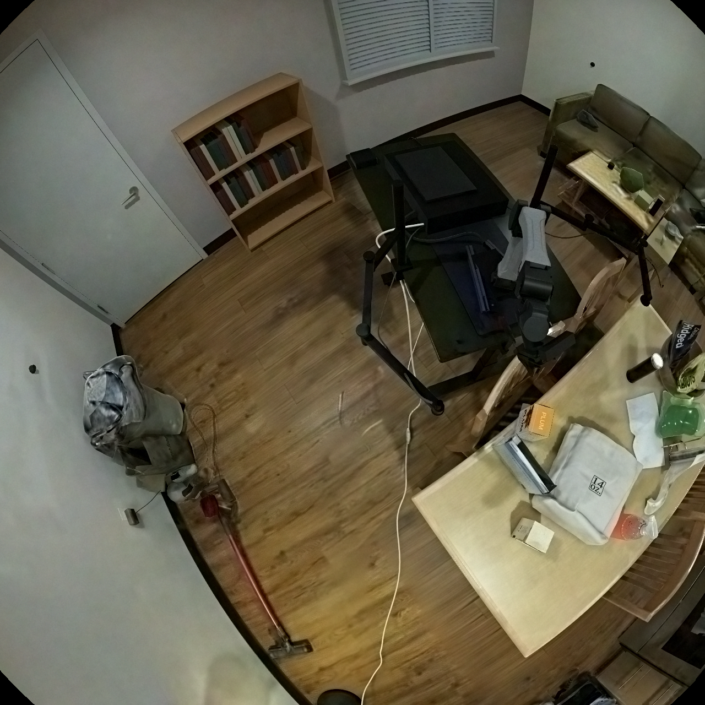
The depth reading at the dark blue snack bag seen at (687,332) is 71.1 cm.
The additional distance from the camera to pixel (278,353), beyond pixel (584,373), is 104.8 cm.
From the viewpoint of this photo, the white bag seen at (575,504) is 69.8 cm away.
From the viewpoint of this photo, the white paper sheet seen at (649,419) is 84.6 cm away.
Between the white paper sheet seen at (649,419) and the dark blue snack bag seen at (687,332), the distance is 35.5 cm.
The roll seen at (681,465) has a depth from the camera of 69.4 cm.
